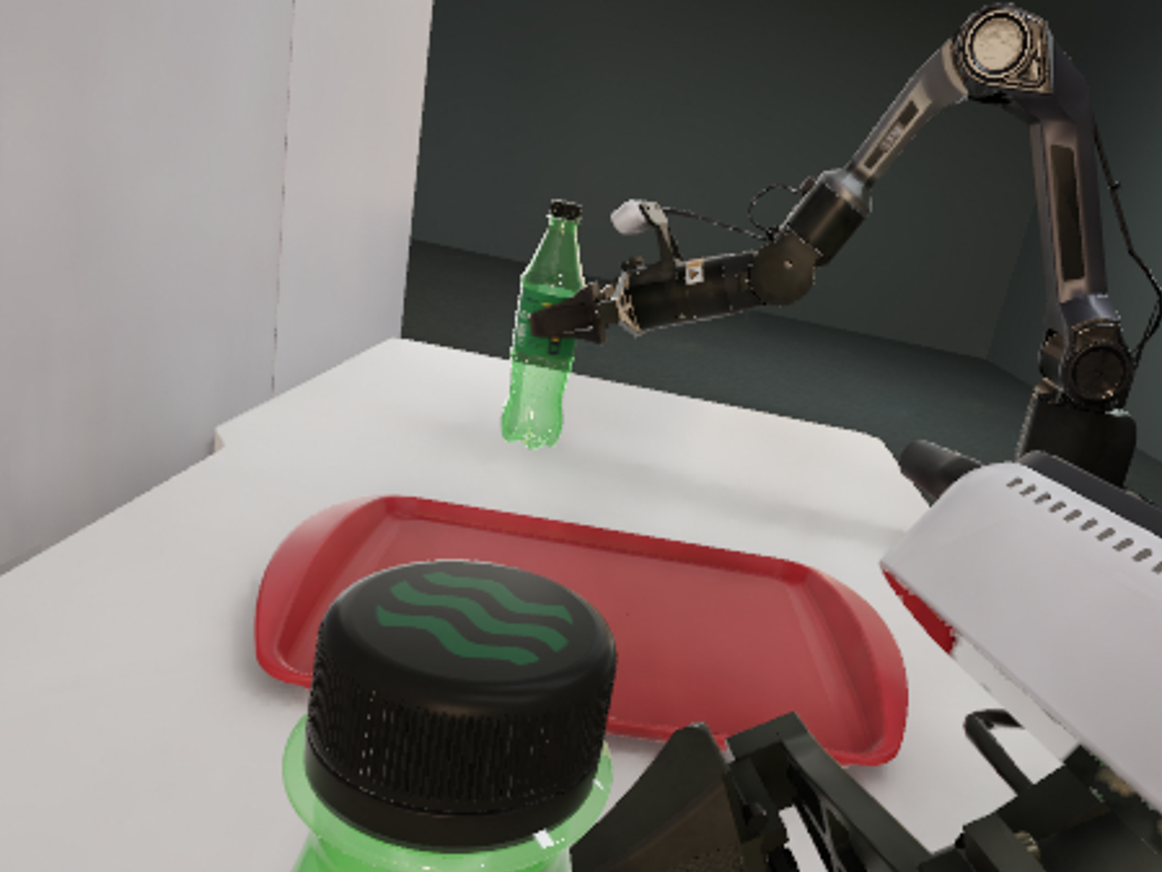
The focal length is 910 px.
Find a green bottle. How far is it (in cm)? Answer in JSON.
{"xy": [560, 270], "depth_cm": 85.9}
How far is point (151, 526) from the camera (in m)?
0.60
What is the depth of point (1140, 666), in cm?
9.4
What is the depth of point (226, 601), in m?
0.53
